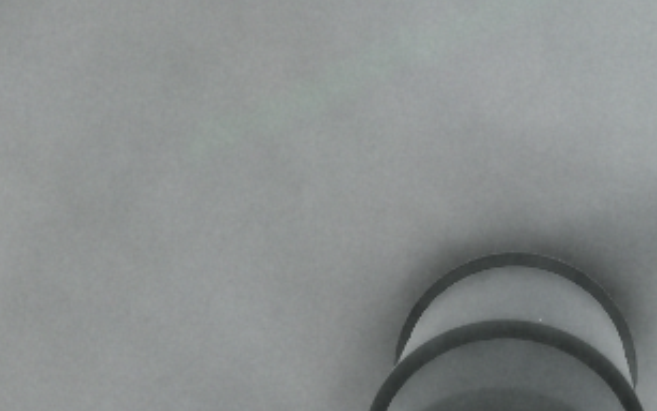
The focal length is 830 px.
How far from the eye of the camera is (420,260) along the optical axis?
15.2 cm

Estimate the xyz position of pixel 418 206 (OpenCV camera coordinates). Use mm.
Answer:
(17, 0, 152)

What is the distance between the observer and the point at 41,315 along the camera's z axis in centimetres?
17.0

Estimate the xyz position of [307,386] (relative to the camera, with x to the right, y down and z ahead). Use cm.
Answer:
(-0.4, 3.4, 15.8)

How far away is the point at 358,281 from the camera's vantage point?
6.10 inches

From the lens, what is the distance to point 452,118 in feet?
0.491

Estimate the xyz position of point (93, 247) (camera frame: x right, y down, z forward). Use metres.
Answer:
(-0.041, 0.009, 0.167)

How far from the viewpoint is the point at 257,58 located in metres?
0.157

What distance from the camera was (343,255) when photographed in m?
0.155

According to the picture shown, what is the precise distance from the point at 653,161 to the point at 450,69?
39 mm

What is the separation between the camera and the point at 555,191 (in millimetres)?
146

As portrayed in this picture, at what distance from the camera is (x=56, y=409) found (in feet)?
0.559

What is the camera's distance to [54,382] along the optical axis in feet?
0.558
